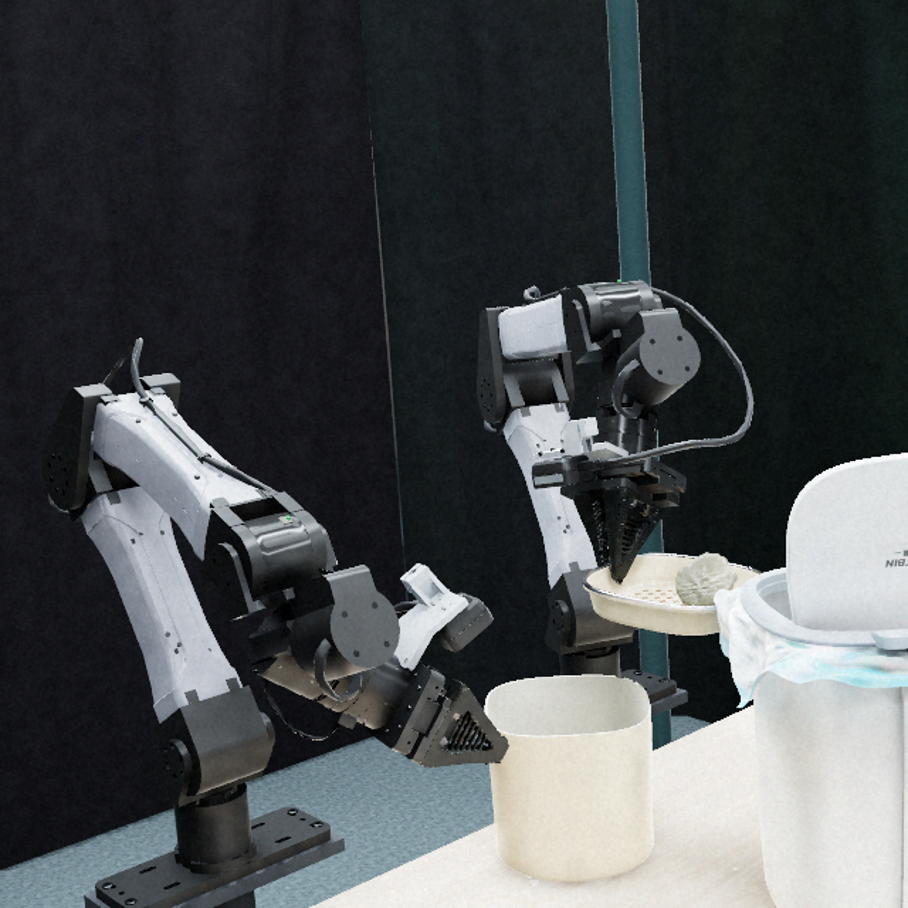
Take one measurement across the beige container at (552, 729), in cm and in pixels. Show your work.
True size ≈ 13.3 cm
Opposite edges: (491, 780), (652, 776)
Size in pixels = √((652 - 491)² + (780 - 776)²) = 161 px
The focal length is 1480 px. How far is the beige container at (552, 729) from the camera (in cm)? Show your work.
Distance = focal length × true size / size in pixels = 1480 × 13.3 / 161 = 122.3 cm
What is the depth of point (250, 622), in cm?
303.4
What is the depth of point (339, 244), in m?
3.06
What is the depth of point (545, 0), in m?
3.00
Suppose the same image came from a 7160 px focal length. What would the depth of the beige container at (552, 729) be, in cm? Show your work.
Distance = focal length × true size / size in pixels = 7160 × 13.3 / 161 = 591.5 cm
